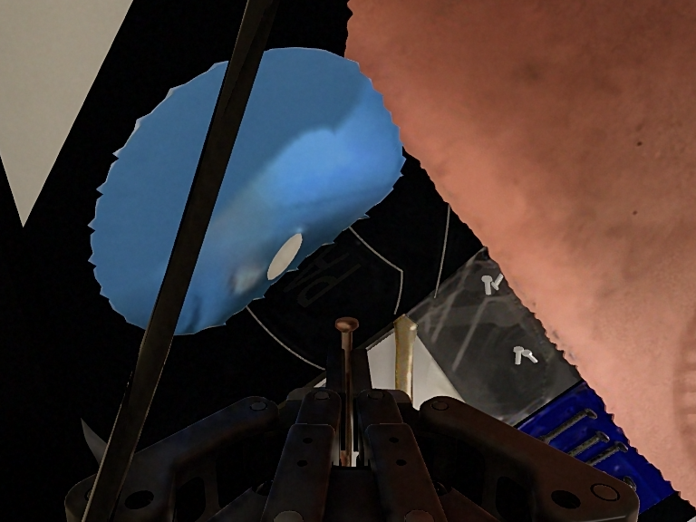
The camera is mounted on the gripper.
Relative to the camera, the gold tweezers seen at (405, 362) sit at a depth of 20.6 centimetres.
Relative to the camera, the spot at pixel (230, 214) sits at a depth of 18.2 centimetres.
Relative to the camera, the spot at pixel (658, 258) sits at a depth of 20.5 centimetres.
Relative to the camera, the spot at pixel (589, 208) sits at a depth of 19.9 centimetres.
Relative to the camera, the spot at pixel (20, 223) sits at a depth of 19.9 centimetres.
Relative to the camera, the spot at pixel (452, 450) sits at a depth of 14.7 centimetres.
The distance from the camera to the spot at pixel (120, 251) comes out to 18.6 centimetres.
